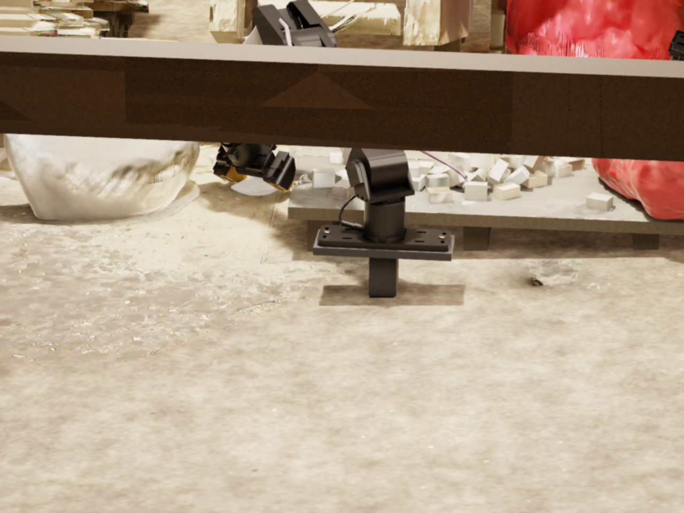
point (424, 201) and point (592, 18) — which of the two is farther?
point (592, 18)

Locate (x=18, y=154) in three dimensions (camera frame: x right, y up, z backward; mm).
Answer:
(-536, 169, -4113)

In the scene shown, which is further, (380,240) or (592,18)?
(592,18)

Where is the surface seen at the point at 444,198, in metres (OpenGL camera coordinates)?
(0.164, 0.092, -3.957)

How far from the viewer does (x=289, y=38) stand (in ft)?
12.640

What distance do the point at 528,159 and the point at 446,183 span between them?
142 mm

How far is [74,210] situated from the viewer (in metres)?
4.163

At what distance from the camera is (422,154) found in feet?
13.720

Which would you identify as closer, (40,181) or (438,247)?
(438,247)

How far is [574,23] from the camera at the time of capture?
15.077 feet

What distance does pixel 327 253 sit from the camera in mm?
3760

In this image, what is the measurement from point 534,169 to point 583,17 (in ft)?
2.137

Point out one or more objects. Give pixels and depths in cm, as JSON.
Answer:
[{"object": "cream block", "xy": [437, 194], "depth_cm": 395.2}]

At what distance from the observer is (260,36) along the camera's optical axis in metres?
3.916

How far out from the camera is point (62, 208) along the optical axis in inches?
164.14

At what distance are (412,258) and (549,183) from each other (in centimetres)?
39.9

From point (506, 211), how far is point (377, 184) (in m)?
0.281

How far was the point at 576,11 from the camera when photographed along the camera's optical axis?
4.593 meters
